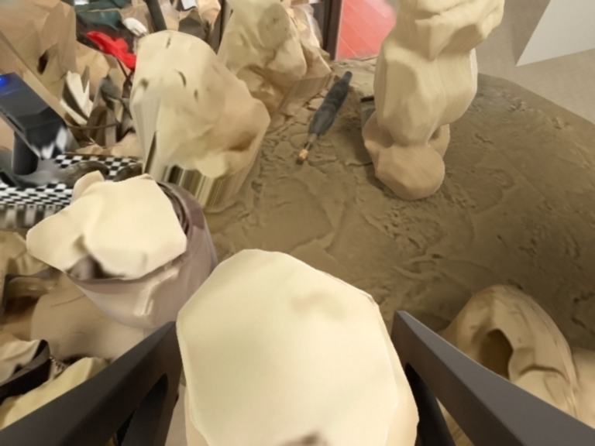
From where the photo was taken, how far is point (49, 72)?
1.581 ft

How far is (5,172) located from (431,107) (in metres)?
0.360

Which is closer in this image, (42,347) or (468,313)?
(468,313)

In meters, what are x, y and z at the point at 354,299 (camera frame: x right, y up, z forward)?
(0.013, -0.017, 0.080)

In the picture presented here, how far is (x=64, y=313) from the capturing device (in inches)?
11.33

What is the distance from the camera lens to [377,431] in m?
0.071

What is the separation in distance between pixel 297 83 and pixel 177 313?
0.922 ft

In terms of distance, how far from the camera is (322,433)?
0.216ft

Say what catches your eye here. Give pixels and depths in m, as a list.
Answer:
- black electronic box (29, 145): 0.266 m
- pale figurine (401, 138): 0.300 m

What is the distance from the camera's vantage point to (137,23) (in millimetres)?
747

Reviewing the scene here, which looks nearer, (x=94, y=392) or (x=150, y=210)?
(x=94, y=392)

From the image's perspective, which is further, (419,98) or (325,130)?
(325,130)

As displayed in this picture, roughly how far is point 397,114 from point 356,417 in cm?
26.4

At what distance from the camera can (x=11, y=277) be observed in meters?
0.301

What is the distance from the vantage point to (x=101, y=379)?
7.4cm

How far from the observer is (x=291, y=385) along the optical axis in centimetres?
6.5

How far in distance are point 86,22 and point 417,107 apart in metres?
0.686

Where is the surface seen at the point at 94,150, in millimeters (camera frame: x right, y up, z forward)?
(-229, 82, 403)
